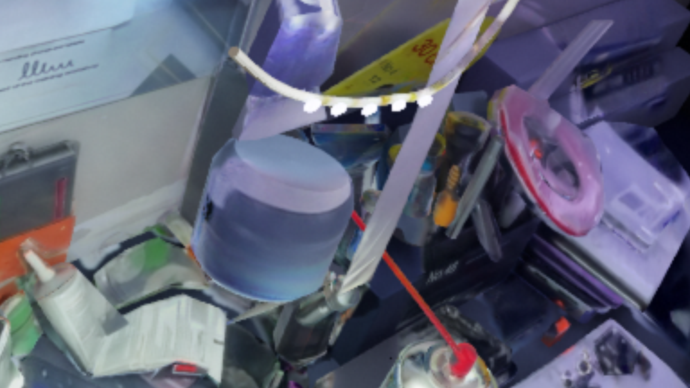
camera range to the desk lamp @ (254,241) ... 36.2 cm.
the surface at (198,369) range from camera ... 67.5 cm.
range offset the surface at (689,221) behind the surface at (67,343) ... 24.0 cm.
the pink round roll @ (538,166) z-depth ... 70.8 cm.
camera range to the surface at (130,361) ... 67.0 cm.
